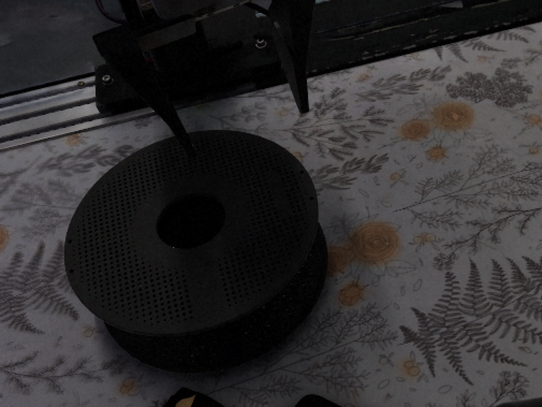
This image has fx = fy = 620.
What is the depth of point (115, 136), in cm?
64.9
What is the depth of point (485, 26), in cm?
69.3
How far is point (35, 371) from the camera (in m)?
0.498
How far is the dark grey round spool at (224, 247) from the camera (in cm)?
46.4
